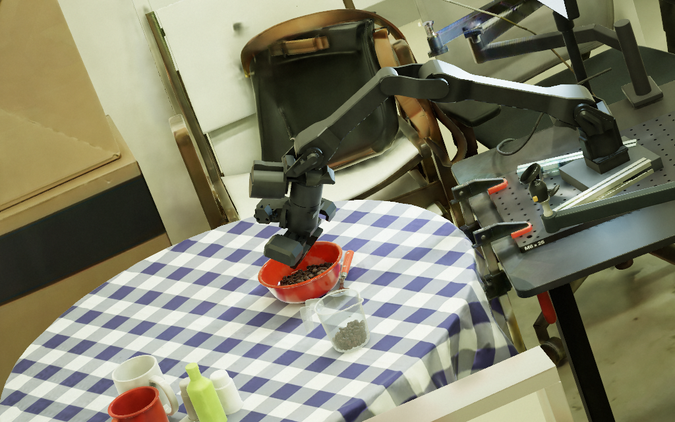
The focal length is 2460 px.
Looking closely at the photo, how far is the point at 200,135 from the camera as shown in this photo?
557.9 cm

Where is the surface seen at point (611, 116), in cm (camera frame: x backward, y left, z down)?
(-434.9, -48.3, -16.7)

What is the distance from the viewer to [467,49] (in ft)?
18.187

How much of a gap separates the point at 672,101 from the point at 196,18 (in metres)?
1.344

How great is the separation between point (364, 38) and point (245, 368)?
3.885 feet

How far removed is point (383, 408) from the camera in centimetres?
411.3

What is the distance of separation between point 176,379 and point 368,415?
1.430 feet

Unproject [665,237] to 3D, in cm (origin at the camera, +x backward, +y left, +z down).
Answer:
(-419.0, -55.8, 4.5)

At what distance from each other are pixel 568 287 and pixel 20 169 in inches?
54.11

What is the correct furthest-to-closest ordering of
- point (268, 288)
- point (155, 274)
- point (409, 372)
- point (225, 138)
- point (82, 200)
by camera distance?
1. point (225, 138)
2. point (82, 200)
3. point (155, 274)
4. point (268, 288)
5. point (409, 372)

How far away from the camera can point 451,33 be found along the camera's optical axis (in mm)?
4769

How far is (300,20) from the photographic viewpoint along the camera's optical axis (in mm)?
5364

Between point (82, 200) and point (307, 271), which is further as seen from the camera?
point (82, 200)

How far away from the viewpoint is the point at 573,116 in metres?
4.354

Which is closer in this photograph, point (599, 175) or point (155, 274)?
point (599, 175)

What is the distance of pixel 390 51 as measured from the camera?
17.274 ft

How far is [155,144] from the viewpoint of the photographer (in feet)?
18.872
